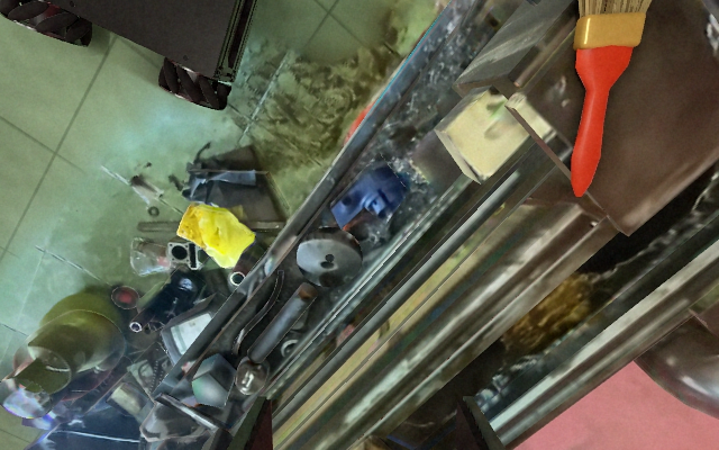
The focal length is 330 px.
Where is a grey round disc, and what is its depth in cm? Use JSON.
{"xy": [311, 264], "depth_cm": 51.1}
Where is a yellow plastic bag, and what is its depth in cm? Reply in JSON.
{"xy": [225, 227], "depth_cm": 96.7}
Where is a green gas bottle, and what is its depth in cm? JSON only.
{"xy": [56, 368], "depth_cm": 99.7}
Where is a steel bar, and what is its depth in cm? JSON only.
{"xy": [257, 349], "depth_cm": 53.2}
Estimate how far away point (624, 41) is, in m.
0.203
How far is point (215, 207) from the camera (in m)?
0.970
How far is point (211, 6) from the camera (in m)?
0.636
